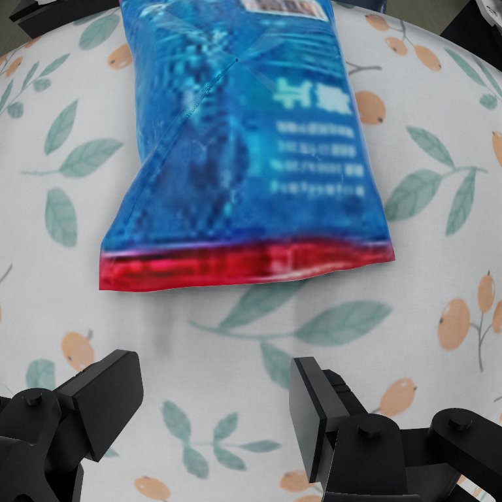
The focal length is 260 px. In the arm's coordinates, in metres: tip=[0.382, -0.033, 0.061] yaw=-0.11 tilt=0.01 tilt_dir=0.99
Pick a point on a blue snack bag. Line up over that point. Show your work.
Blue snack bag: at (215, 180)
Spot straight below the gripper: (220, 355)
Offset right in the image ≈ 0.000 m
Offset up in the image ≈ 0.068 m
Image right, in the arm's axes = (cos(yaw), sin(yaw)) = (cos(-0.11), sin(-0.11)) = (0.994, -0.110)
Image up, in the arm's axes = (-sin(yaw), cos(yaw)) = (0.110, 0.994)
Move = offset right · image right + offset up · image up = 0.000 · (0.994, -0.110) + 0.068 · (0.110, 0.994) = (0.007, 0.068) m
New position = tip + move = (0.382, -0.033) + (0.007, 0.068) = (0.389, 0.035) m
Distance to move = √(0.007² + 0.068²) = 0.068 m
Already lined up (within 0.02 m)? 0.068 ≥ 0.02, so no
